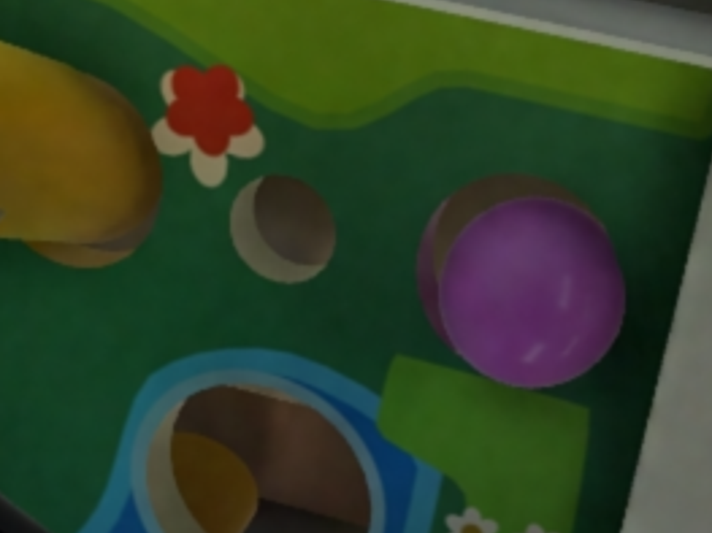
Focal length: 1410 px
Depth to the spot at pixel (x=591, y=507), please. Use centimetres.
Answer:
13.5
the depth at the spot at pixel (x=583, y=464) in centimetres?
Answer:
13.4
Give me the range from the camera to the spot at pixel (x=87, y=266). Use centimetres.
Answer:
14.6
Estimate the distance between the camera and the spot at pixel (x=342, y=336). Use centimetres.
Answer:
13.8
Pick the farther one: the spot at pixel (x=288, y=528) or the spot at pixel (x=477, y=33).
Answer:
spot at pixel (x=288, y=528)
